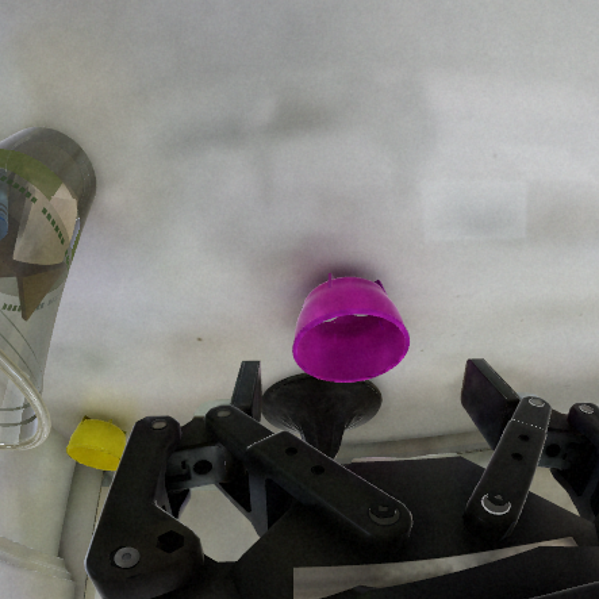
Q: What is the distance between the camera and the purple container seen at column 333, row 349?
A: around 9.1 inches
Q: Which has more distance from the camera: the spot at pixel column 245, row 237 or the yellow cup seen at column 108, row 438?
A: the yellow cup seen at column 108, row 438
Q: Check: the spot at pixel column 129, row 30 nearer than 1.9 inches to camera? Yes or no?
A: no
